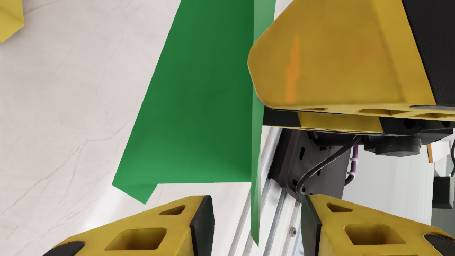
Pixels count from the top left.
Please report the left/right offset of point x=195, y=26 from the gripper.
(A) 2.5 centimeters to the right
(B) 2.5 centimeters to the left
B
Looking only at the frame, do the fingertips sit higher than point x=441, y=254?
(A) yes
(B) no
A
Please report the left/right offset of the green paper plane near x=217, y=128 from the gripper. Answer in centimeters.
1.7 centimeters to the left
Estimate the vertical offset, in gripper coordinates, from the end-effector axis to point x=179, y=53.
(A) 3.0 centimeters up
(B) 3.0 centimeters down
A
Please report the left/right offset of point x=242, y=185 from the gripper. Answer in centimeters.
1.9 centimeters to the left
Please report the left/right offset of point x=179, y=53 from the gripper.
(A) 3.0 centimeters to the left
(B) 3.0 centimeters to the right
A
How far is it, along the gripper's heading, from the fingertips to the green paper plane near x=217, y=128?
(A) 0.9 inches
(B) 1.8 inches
B
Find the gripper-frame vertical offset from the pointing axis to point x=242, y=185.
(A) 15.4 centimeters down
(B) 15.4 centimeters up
A
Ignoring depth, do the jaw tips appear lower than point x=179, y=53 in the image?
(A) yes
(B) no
A
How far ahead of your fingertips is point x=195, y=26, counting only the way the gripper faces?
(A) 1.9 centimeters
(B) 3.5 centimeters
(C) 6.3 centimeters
C
